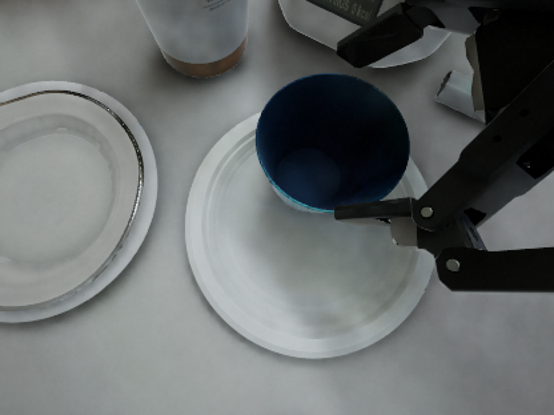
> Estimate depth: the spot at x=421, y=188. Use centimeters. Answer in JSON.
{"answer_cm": 23.0}
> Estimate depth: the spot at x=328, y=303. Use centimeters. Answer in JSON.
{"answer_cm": 22.4}
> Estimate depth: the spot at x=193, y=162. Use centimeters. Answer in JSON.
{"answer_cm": 23.6}
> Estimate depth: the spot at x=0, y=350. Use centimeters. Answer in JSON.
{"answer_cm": 20.1}
